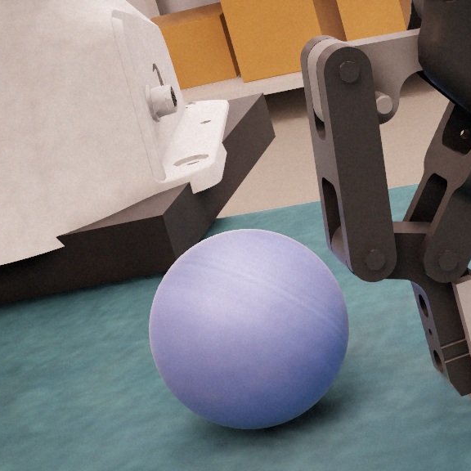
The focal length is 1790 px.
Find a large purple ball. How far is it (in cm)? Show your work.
Location: (254, 362)
Endpoints: (178, 258), (319, 399)
Apparent span = √((319 − 178)² + (399 − 258)²) = 199 px
Actual span ≈ 6.2 cm
Depth = focal length × actual span ÷ apparent span = 1790 × 6.2 ÷ 199 = 55.8 cm
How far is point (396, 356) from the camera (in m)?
0.605
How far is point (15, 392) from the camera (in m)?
0.676
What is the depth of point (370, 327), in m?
0.640
